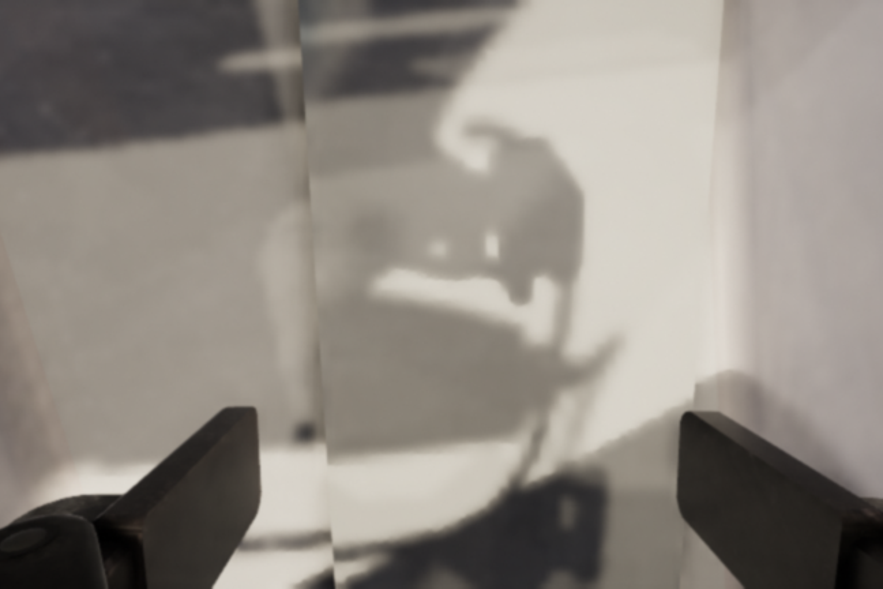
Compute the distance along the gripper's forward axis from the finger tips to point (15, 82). 5.2 cm.
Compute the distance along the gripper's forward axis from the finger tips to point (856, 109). 4.9 cm.
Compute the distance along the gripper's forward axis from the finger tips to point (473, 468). 7.5 cm.
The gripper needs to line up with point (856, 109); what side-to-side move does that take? Right: 12.0 cm.
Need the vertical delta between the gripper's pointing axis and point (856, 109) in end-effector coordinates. Up: 8.0 cm.
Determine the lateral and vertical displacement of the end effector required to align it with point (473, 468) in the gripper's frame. Right: 1.0 cm and down: 4.7 cm.
